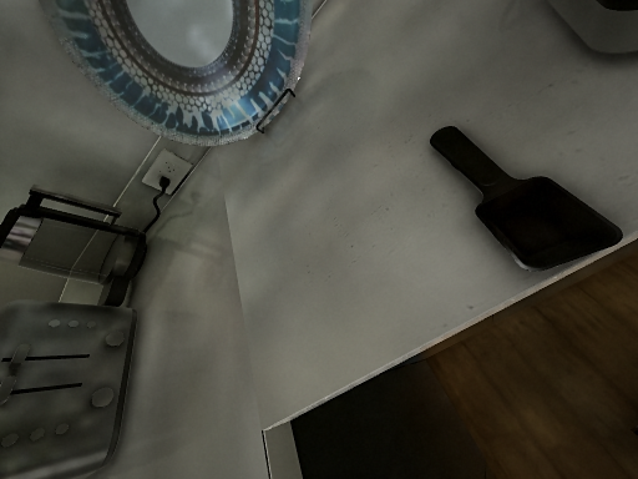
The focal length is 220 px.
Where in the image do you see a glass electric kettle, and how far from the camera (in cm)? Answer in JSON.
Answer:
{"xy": [33, 246], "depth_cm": 48.1}

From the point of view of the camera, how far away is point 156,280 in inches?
20.99

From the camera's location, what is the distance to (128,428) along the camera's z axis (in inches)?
15.03

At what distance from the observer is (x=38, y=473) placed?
0.314 metres

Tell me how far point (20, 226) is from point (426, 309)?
2.569ft

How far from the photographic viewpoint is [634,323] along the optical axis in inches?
25.84

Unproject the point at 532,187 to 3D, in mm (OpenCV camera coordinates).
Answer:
(141, -34, 146)

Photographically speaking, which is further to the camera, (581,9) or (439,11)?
(439,11)

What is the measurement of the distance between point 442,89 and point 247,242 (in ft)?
1.038

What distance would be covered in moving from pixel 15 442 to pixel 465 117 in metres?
0.696

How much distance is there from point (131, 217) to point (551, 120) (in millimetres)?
903

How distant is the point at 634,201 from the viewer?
128 mm

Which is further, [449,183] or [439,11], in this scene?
[439,11]

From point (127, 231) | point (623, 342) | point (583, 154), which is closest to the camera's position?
point (583, 154)

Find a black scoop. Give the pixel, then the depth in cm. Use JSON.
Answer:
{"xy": [515, 220], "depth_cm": 15.6}

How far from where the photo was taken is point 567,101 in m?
0.163

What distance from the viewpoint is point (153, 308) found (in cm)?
48.6

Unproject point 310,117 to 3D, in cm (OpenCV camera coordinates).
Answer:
(-1.3, -19.9, 36.3)

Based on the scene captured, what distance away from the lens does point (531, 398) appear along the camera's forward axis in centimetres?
72.7
